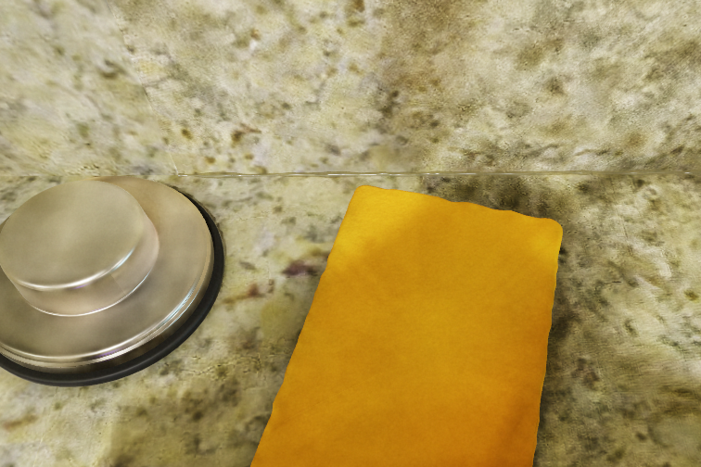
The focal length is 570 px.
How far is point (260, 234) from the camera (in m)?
0.20
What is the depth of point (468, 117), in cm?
19.6
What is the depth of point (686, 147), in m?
0.21
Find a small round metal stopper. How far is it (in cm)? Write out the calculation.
Pixel: (52, 307)
Endpoints: (76, 180), (115, 379)
Size in the image = √((115 − 76)² + (379 − 180)²) = 203 px
Real size ≈ 6.5 cm
Distance from the camera = focal length × real size / size in the image = 570 × 6.5 / 203 = 18.3 cm
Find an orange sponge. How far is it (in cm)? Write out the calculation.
Pixel: (385, 415)
Endpoints: (288, 364), (539, 417)
Size in the image = √((539 − 288)² + (417 − 364)²) = 257 px
Real size ≈ 6.8 cm
Distance from the camera = focal length × real size / size in the image = 570 × 6.8 / 257 = 15.1 cm
